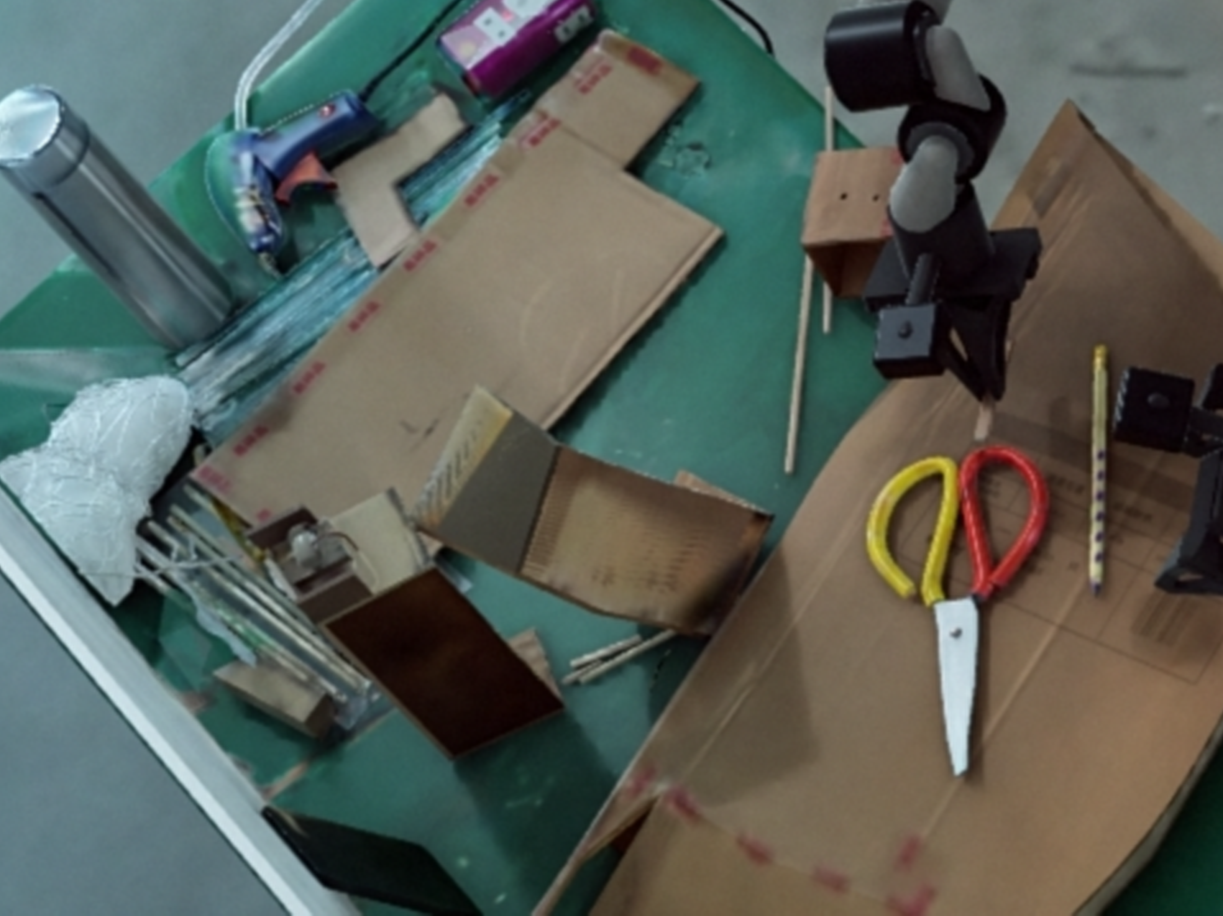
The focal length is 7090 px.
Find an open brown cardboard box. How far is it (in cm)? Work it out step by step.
Position in the image: (679, 582)
Edges: (556, 596), (616, 463)
Size in pixels = √((616 - 556)² + (596 - 463)²) = 146 px
Actual size ≈ 9.3 cm
Depth = focal length × actual size / size in pixels = 7090 × 9.3 / 146 = 451.6 cm
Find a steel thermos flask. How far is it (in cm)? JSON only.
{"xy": [85, 200], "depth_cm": 465.5}
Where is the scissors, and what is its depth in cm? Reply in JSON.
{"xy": [960, 656], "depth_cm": 436.1}
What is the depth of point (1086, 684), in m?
4.334
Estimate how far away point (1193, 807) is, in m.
4.320
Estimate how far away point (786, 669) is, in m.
4.412
